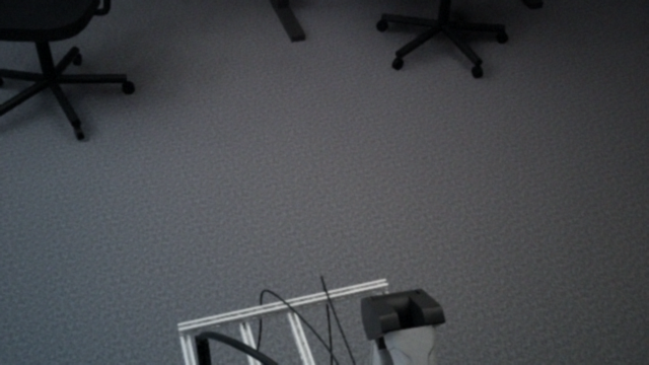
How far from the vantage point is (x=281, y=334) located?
242.1 centimetres

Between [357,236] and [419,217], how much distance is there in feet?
0.83

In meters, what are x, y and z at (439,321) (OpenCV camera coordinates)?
(0.156, 0.189, 1.060)

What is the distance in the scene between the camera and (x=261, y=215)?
283.9 centimetres

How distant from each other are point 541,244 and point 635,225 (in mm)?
380

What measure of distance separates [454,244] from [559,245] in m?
0.37

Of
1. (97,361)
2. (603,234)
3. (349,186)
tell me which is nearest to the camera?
(97,361)

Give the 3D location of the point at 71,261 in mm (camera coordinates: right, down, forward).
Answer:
(-857, 266, 2647)

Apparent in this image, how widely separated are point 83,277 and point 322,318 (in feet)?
2.66

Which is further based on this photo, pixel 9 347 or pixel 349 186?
pixel 349 186

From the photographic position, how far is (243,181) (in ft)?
9.79

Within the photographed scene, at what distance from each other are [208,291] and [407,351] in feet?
5.21

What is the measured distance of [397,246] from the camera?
272.5 centimetres

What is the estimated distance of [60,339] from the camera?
2392 mm

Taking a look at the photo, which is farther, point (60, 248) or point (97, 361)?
point (60, 248)

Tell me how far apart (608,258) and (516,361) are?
1.967ft

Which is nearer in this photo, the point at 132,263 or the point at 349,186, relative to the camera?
the point at 132,263

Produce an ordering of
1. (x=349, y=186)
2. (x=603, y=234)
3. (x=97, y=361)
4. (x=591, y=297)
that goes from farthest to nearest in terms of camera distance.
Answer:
(x=349, y=186), (x=603, y=234), (x=591, y=297), (x=97, y=361)

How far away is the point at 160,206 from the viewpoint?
9.412 feet

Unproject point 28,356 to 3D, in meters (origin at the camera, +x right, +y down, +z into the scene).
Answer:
(-0.886, 0.521, 2.340)

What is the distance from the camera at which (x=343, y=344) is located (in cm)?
239.4

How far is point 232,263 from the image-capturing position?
2652 millimetres

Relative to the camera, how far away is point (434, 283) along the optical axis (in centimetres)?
259.5
